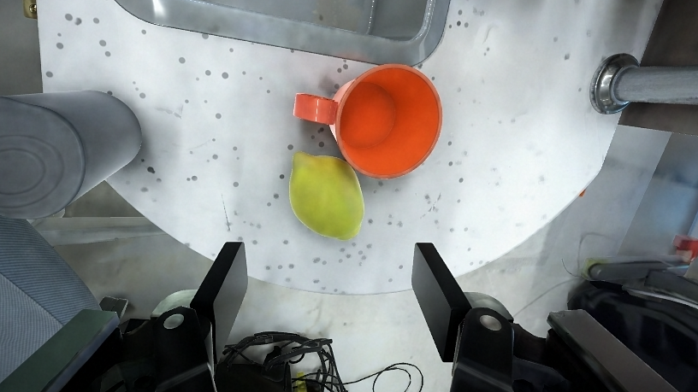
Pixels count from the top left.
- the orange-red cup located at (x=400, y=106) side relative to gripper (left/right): right
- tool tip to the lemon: 3.4 cm
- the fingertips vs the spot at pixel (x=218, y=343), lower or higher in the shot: higher
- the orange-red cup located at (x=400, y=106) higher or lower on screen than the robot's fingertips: higher
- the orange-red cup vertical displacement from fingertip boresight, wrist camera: up by 5.1 cm
